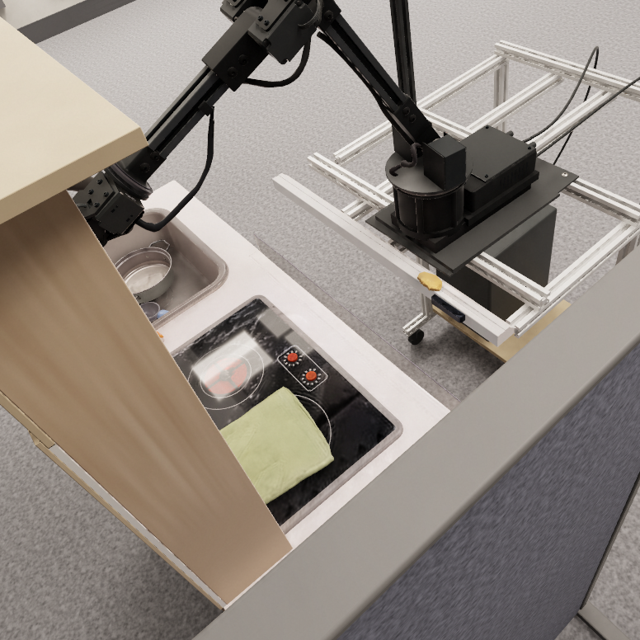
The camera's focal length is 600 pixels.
### does the spot at pixel (289, 501) sit closer to the lens than the spot at pixel (63, 305) does
True or false?
False

### So which is further, the spot at pixel (289, 165) or the spot at pixel (40, 585)? Answer in a sentence.
The spot at pixel (289, 165) is farther.

### Compute the depth of the spot at pixel (313, 570) in camera coordinates. Answer in a sentence.
I'd estimate 0.292m.

### At what distance from the camera does the spot at pixel (222, 585) appear? Answer in a sentence.
The camera is 0.515m from the spot at pixel (222, 585).

### Say the depth of the spot at pixel (329, 97). Answer in a sentence.
It's roughly 2.330m from the lens.

### What's the spatial distance between the spot at pixel (289, 165) and the spot at pixel (313, 570)? Tell me briefly.
About 1.910m, straight-line.

### The spot at pixel (289, 501) from the spot at pixel (222, 585), distance? Tell me briefly.
About 0.100m.

